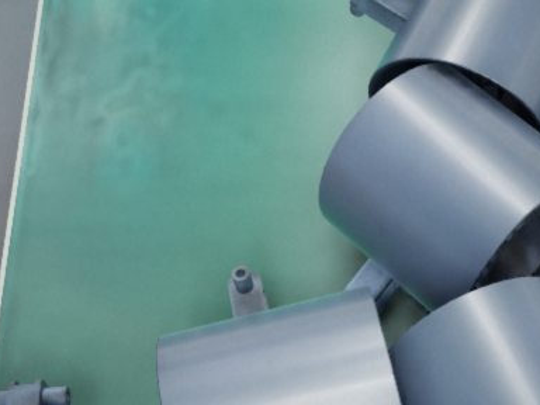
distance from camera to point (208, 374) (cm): 29.7
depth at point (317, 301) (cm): 31.2
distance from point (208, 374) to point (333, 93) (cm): 13.2
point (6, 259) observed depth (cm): 38.9
